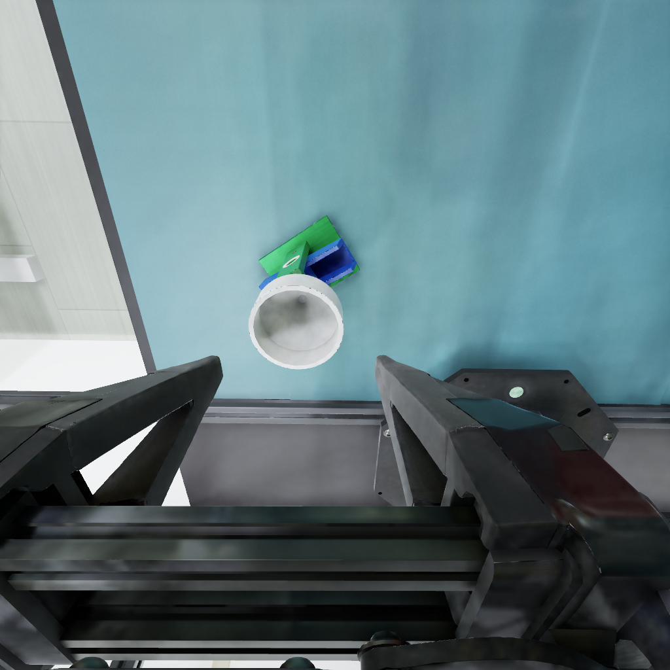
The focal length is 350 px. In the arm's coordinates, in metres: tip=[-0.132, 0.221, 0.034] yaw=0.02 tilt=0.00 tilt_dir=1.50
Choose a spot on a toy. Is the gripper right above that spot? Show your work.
Toy: pixel (311, 266)
Where the gripper would land: (308, 305)
Offset right in the picture ≈ -0.001 m
Offset up in the picture ≈ 0.009 m
Picture right, in the arm's axes = (cos(yaw), sin(yaw)) = (cos(0.02), sin(0.02)) = (1.000, 0.020)
Picture up, in the arm's axes = (-sin(yaw), cos(yaw)) = (-0.020, 1.000)
Move = offset right × picture right + offset up × picture up = -0.001 × (1.000, 0.020) + 0.009 × (-0.020, 1.000) = (-0.001, 0.009) m
Target = tip + move = (-0.132, 0.221) + (-0.001, 0.009) = (-0.133, 0.230) m
Distance to move = √((-0.001)² + 0.009²) = 0.009 m
Lined up (within 0.02 m)? 0.009 < 0.02, so yes
